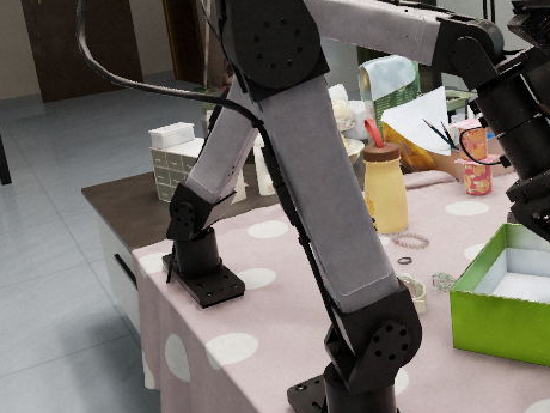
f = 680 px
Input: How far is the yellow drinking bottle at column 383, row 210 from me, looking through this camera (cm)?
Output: 110.5
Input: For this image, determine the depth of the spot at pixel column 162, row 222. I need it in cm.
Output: 134.3
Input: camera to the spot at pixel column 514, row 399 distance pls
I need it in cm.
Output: 67.5
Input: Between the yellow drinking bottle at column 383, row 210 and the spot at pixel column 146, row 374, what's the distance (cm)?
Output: 47.5
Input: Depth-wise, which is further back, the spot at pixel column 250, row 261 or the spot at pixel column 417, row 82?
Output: spot at pixel column 417, row 82
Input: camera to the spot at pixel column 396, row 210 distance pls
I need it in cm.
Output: 110.5
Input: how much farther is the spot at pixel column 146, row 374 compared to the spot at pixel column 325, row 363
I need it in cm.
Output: 37.0
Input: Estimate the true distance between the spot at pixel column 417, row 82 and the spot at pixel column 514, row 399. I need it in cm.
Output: 102.2
